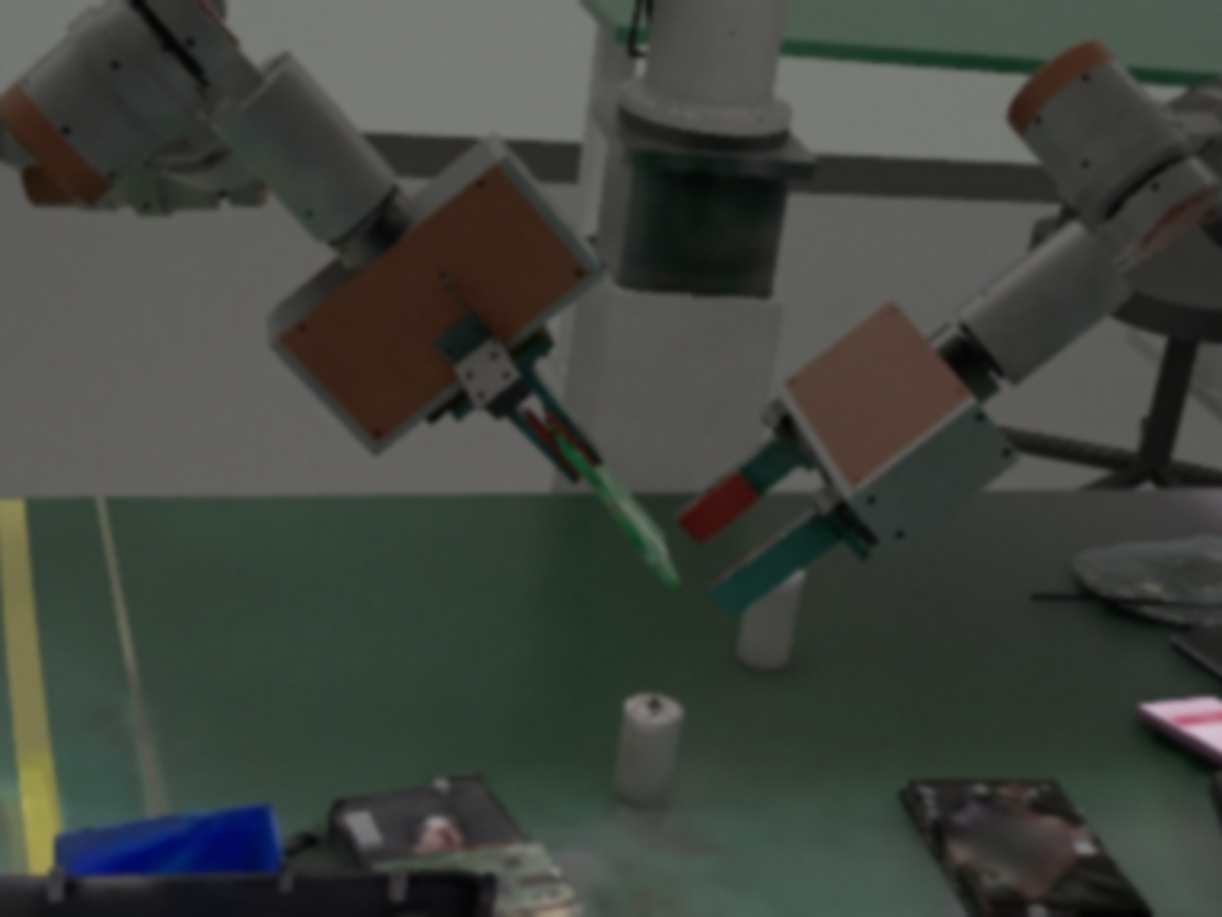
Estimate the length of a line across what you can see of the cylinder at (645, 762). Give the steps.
Real span ≈ 6.8 cm
Edge pixels: (638, 808), (656, 694)
Apparent span = √((656 − 638)² + (808 − 694)²) = 115 px
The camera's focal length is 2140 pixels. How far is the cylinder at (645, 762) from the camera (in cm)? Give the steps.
Depth = focal length × real span / apparent span = 2140 × 6.8 / 115 = 126.5 cm
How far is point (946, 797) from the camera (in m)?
1.268
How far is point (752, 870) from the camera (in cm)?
120.1
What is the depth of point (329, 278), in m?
1.079
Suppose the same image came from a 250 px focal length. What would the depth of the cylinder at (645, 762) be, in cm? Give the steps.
Depth = focal length × real span / apparent span = 250 × 6.8 / 115 = 14.8 cm
